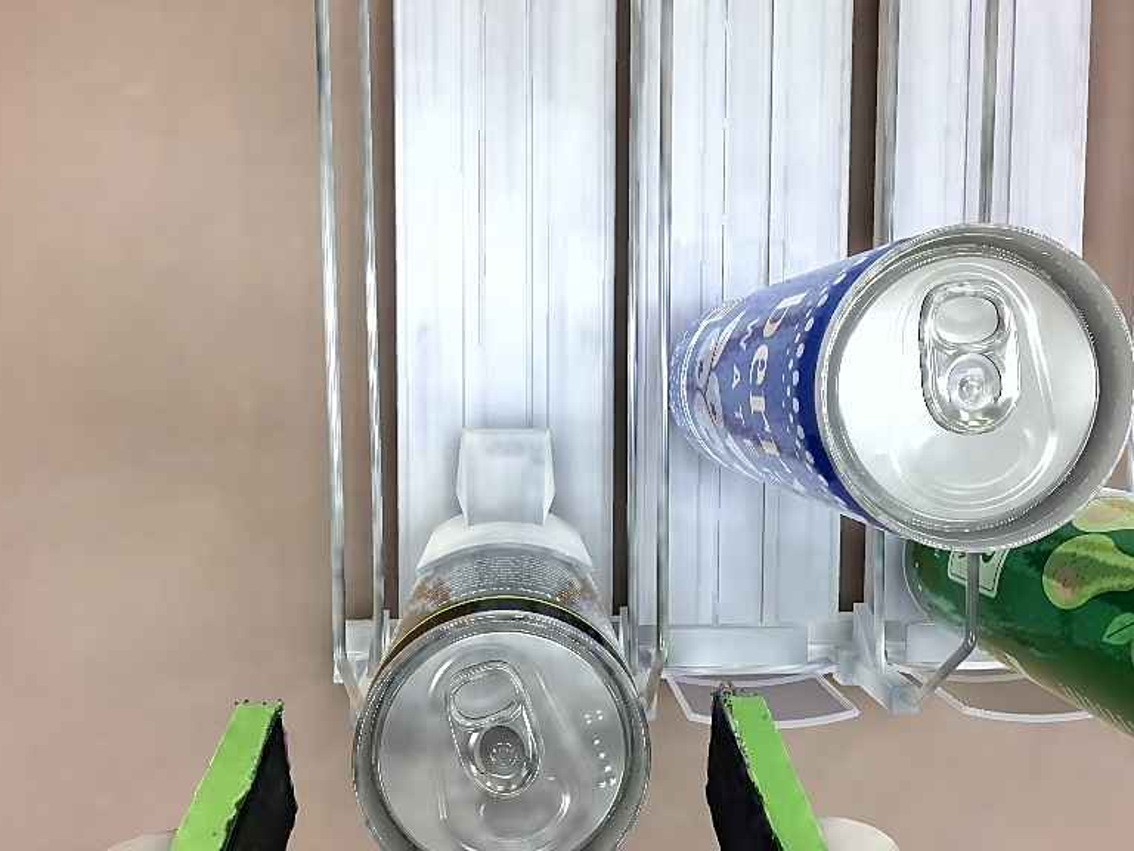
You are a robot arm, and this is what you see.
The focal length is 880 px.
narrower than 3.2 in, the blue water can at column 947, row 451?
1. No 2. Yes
2
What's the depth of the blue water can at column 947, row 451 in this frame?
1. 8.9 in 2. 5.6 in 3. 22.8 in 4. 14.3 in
2
